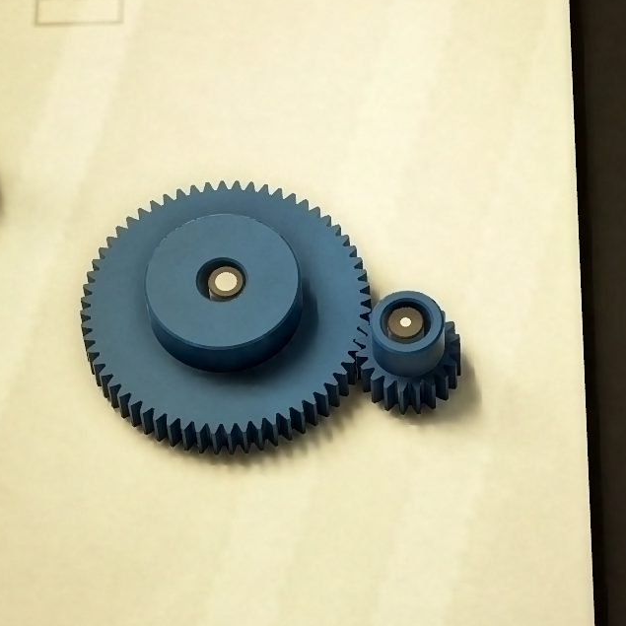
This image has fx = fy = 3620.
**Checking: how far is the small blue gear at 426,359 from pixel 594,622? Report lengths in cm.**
roughly 7 cm

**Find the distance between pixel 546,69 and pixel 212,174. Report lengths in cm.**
roughly 8 cm

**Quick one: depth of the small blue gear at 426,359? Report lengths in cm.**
roughly 76 cm

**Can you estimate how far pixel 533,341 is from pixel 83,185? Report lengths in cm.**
roughly 11 cm

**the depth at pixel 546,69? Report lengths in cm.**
roughly 81 cm

